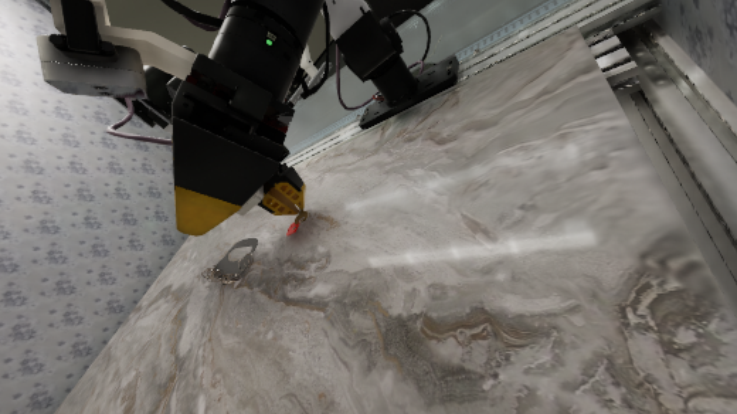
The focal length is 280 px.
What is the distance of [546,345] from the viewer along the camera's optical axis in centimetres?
16.7

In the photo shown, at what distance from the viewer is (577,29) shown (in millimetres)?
318

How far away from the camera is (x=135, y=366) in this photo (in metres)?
0.520

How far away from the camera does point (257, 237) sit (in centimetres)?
53.5

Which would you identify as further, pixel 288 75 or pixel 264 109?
pixel 288 75

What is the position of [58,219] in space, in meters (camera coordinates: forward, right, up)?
(0.751, -0.879, -0.030)

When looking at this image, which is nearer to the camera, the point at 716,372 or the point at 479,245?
the point at 716,372

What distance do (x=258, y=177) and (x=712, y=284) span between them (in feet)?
0.791

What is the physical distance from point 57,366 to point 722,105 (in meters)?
1.293

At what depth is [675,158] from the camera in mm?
236

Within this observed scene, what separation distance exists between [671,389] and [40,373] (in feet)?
3.795

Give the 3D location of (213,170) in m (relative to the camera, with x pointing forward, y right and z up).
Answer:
(0.150, -0.087, 0.021)

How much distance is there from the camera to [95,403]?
0.530 meters

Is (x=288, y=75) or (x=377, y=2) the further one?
(x=377, y=2)

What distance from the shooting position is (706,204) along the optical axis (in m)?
0.207

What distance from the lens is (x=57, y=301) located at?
72.6 centimetres

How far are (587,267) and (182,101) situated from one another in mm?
254

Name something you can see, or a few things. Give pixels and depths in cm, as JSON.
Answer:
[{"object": "grey key holder", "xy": [230, 270], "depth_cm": 50.8}]
